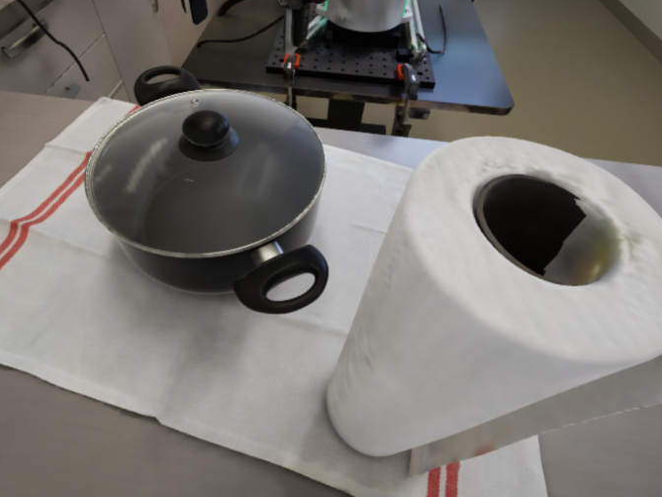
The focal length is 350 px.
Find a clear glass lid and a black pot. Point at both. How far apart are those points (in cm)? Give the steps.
Clear glass lid: pixel (153, 173), depth ≈ 33.6 cm
Black pot: pixel (206, 273), depth ≈ 33.2 cm
Gap in the image plane ≈ 10.7 cm
Depth gap = 33.6 - 33.2 = 0.4 cm
Total distance = sqrt(gap in the image plane^2 + depth gap^2) = sqrt(10.7^2 + 0.4^2) = 10.7 cm
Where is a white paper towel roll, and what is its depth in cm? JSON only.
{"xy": [482, 351], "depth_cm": 10.3}
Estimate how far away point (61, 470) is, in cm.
29.3
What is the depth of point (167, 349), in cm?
35.4
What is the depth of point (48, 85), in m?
0.97
